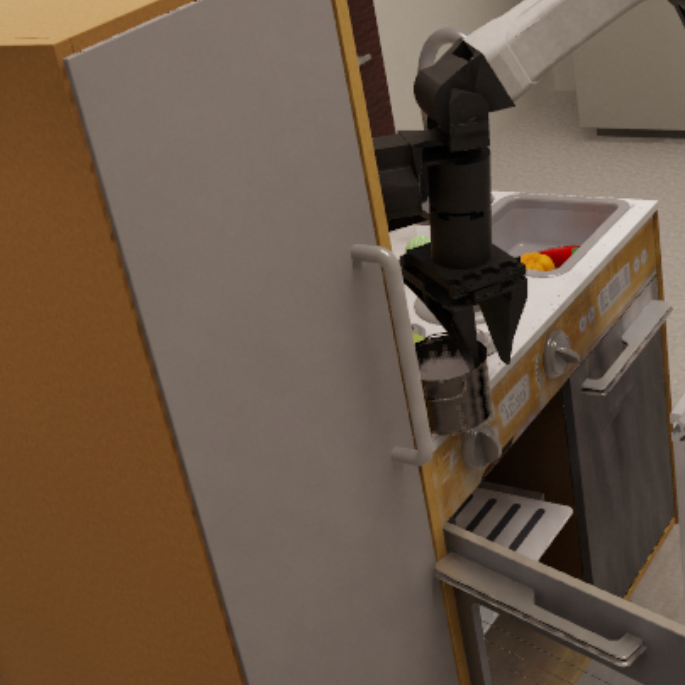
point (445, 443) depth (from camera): 46.7 inches
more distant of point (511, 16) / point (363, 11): point (363, 11)
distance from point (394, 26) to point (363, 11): 53.1 inches
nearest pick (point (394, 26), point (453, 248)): point (453, 248)
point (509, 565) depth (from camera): 45.1 inches
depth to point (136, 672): 41.5 inches
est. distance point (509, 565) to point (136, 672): 13.8 inches
